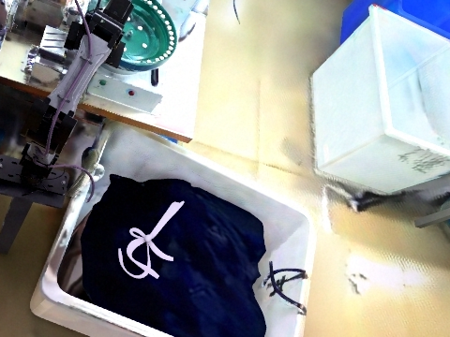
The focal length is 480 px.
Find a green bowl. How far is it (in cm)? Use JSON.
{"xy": [157, 37], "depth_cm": 154.6}
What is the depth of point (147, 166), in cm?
192.3
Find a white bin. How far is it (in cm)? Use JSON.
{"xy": [384, 129], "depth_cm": 237.6}
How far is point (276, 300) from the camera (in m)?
1.893
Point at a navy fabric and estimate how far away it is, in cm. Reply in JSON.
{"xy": [168, 302], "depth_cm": 171.9}
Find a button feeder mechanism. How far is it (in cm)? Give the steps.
Pixel: (51, 71)
Endpoints: (40, 85), (58, 30)
Size in the image = √((58 − 40)² + (85 − 30)²) = 58 px
True size ≈ 18.1 cm
Depth = focal length × true size / size in the image = 480 × 18.1 / 58 = 149.8 cm
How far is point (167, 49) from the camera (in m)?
1.508
